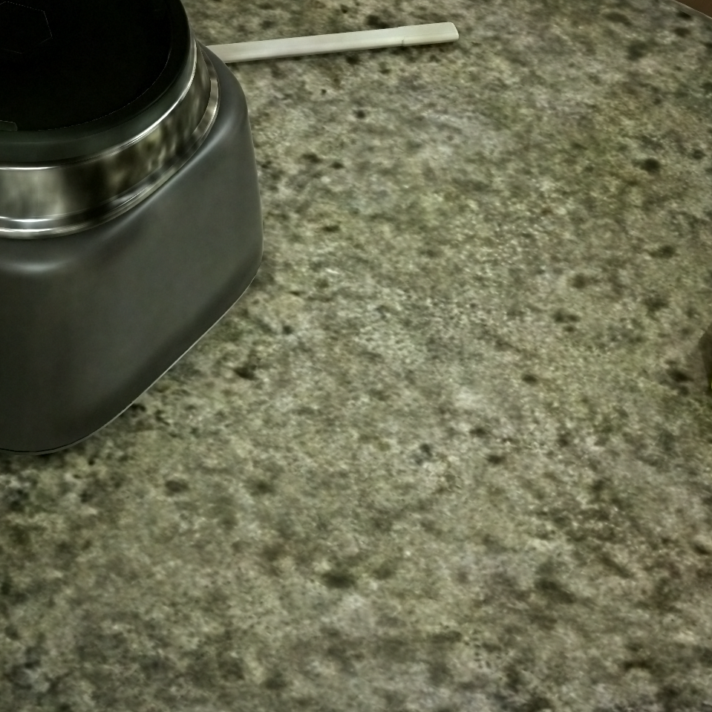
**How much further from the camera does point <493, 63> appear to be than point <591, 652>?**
20.6 centimetres.

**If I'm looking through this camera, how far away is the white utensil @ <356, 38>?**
116.3 centimetres.

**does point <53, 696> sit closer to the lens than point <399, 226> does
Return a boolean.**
True

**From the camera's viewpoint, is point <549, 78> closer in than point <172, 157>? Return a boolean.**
False

